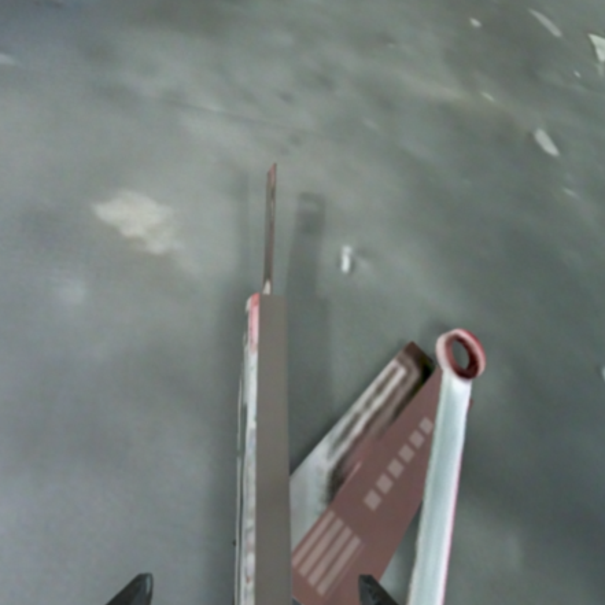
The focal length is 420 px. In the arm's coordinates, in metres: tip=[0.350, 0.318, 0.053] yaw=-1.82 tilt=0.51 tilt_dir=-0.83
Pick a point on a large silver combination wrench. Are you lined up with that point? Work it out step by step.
Large silver combination wrench: pixel (425, 571)
Spot straight below the gripper: (216, 549)
Offset right in the picture ≈ 0.077 m
Offset up in the picture ≈ -0.009 m
Picture right, in the arm's axes = (cos(yaw), sin(yaw)) = (cos(-1.82), sin(-1.82)) = (-0.247, -0.969)
Picture up, in the arm's axes = (-sin(yaw), cos(yaw)) = (0.969, -0.247)
Move = offset right × picture right + offset up × picture up = 0.077 × (-0.247, -0.969) + (-0.009) × (0.969, -0.247) = (-0.028, -0.072) m
Target = tip + move = (0.350, 0.318) + (-0.028, -0.072) = (0.322, 0.246) m
Length of the move = √((-0.028)² + (-0.072)²) = 0.077 m
Lined up (within 0.02 m)? 0.077 ≥ 0.02, so no
